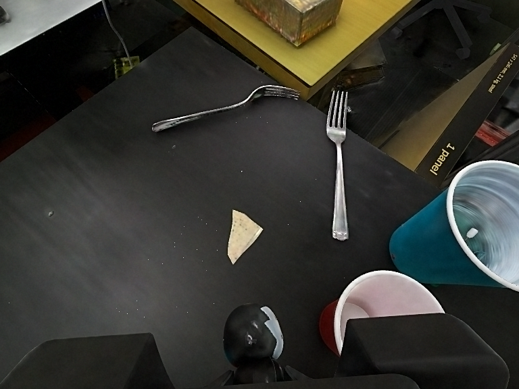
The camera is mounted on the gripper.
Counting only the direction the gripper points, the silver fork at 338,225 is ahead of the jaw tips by 6.7 inches.
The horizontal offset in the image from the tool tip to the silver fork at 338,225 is 3.7 inches right.
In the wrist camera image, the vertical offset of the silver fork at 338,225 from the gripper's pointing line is 0.3 inches up.
